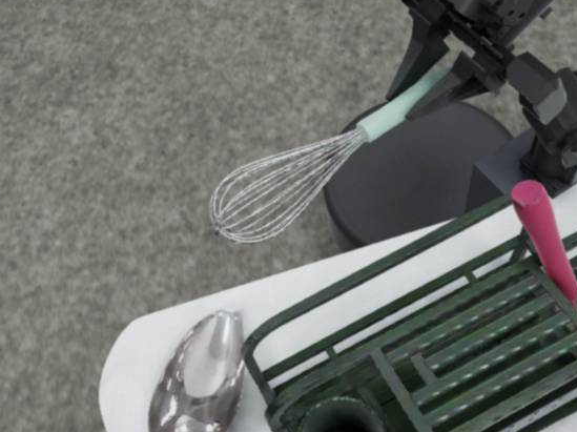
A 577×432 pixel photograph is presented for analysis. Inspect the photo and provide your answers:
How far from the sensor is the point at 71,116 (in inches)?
78.37

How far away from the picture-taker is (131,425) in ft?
2.596

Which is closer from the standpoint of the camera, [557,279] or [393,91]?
[557,279]

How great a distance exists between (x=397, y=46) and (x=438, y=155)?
1.886 feet

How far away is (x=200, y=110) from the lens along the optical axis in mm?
1934

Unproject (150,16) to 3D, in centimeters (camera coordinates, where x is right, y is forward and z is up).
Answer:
(-44.3, 215.6, 64.3)

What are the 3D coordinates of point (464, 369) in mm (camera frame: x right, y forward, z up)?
(133, 512, -116)

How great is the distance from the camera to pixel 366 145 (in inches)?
60.55

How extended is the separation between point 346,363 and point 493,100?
56.97 inches

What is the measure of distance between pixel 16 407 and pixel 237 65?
43.83 inches

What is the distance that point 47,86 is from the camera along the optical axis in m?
2.064

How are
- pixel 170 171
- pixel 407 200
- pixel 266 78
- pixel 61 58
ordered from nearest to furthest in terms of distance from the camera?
pixel 407 200 < pixel 170 171 < pixel 266 78 < pixel 61 58

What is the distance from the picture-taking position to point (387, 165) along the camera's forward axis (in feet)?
4.935

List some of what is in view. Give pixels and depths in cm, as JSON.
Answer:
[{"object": "utensil cup", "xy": [350, 430], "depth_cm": 64.6}, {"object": "kitchen storage rack", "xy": [432, 360], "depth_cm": 51.8}, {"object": "silver metal scoop", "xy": [193, 417], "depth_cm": 78.4}, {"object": "green handled whisk", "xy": [396, 116], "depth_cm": 58.7}]

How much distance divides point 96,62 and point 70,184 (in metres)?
0.450

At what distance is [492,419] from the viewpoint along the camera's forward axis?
492mm

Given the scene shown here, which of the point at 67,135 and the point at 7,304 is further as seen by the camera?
the point at 67,135

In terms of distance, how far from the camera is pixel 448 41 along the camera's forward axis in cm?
193.8
